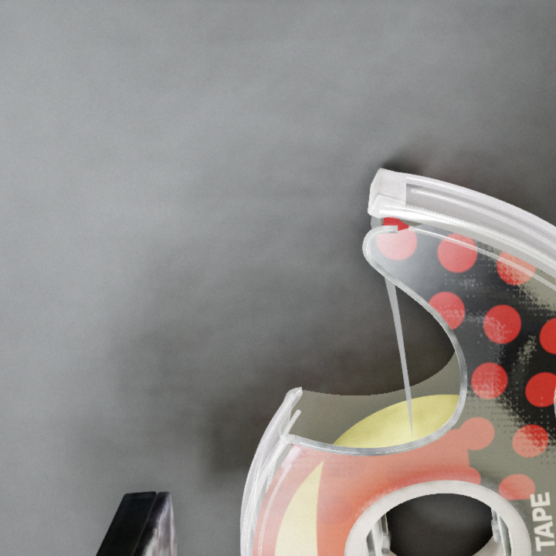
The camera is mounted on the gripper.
1. What side-to-side motion aligns the claw with the spot at (45, 249)? Answer in a sentence.
Measured left/right from the fingertips, the spot at (45, 249) sits 6.5 cm to the left.
2. How far is the spot at (45, 249) beyond where the jaws currently end, along the gripper axis? Answer in a sentence.
Along the gripper's pointing direction, the spot at (45, 249) lies ahead of the fingertips by 1.1 cm.
3. Vertically, in the tool's frame, how far is it from the tool tip's line to the spot at (45, 249)? Answer in a sentence.
Viewed through the wrist-mounted camera, the spot at (45, 249) is displaced vertically from the gripper's boresight by 4.1 cm up.
4. In the approach direction, what's the distance between the fingertips and the spot at (356, 179)? Answer in a sentence.
The spot at (356, 179) lies ahead of the gripper tips, along the gripper axis, by 1.2 cm.
